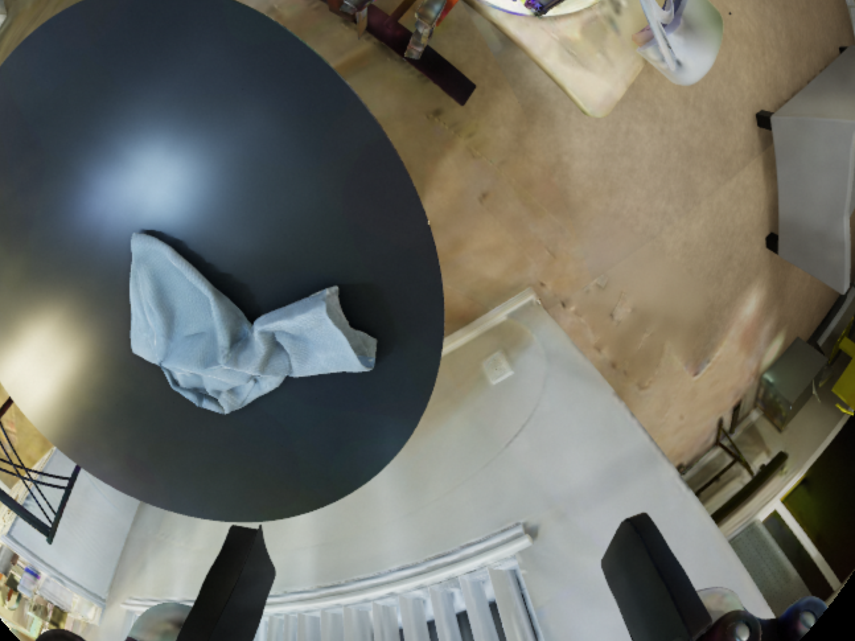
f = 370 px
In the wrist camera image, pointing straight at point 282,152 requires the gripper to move up.
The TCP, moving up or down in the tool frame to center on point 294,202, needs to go 3.2 inches up.
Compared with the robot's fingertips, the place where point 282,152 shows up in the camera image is higher.
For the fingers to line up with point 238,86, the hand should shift 8.1 inches to the left.
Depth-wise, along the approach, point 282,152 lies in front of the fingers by 13.9 inches.
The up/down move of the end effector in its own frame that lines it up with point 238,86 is 8.9 inches up.
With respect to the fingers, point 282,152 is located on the left.
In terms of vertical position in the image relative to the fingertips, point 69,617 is further down.
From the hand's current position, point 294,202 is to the left.
